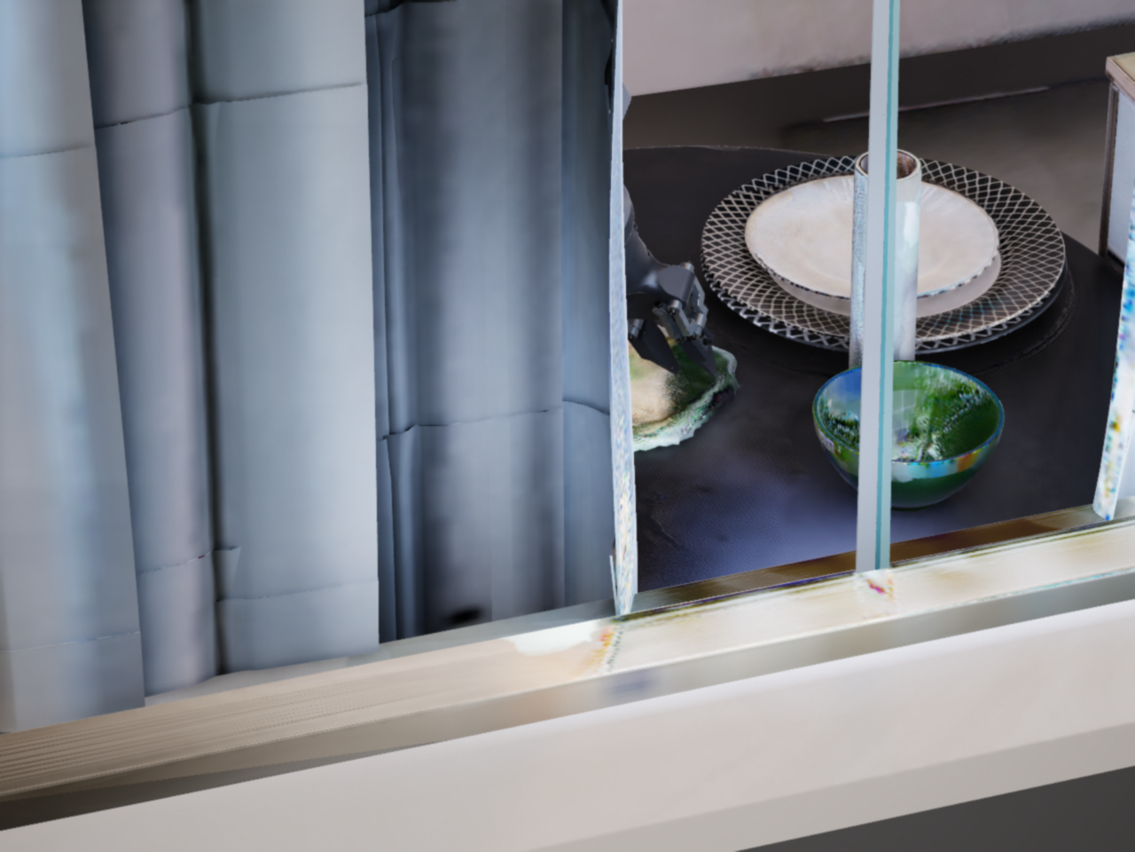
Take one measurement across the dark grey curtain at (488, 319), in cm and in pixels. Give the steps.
Actual size ≈ 11.5 cm
Edge pixels: (385, 320), (561, 319)
Size in the image = √((561 − 385)² + (320 − 319)²) = 176 px
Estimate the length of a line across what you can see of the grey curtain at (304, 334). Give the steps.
Actual size ≈ 9.9 cm
Edge pixels: (207, 337), (373, 333)
Size in the image = √((373 − 207)² + (337 − 333)²) = 166 px
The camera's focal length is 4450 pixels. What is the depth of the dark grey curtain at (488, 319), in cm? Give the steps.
Depth = focal length × actual size ÷ size in the image = 4450 × 11.5 ÷ 176 = 290.8 cm
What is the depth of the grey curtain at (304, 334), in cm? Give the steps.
Depth = focal length × actual size ÷ size in the image = 4450 × 9.9 ÷ 166 = 265.4 cm
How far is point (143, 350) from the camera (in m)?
2.609
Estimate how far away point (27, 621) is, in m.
2.667
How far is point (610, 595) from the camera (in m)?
2.916
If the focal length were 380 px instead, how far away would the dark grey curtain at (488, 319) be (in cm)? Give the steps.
Depth = focal length × actual size ÷ size in the image = 380 × 11.5 ÷ 176 = 24.8 cm
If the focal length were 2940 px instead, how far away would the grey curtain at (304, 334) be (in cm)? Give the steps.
Depth = focal length × actual size ÷ size in the image = 2940 × 9.9 ÷ 166 = 175.3 cm
